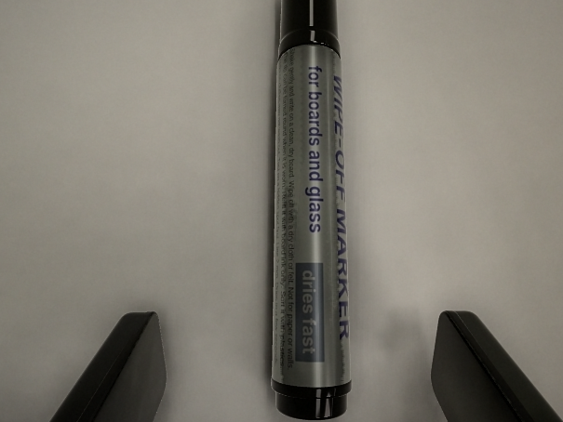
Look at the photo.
Depth estimate for the marker seen at column 311, row 316, please. Answer in millimeters. Answer: 80
Distance of pixel column 195, row 40 from the lens in millimeters? Answer: 117
Let me know the depth of pixel column 201, row 236. Answer in millimeters. Answer: 103
Distance of pixel column 226, row 4 relative to the marker seen at column 311, row 316 in millimeters? Answer: 104
camera to pixel column 227, row 277 distance pls
Answer in millimeters. Answer: 101
Tell me how far it is between pixel column 407, row 387 and pixel column 227, row 277. Answer in millimeters. Answer: 56
Please give distance of pixel column 195, row 40 from pixel column 475, row 210. Answer in millimeters. Answer: 101
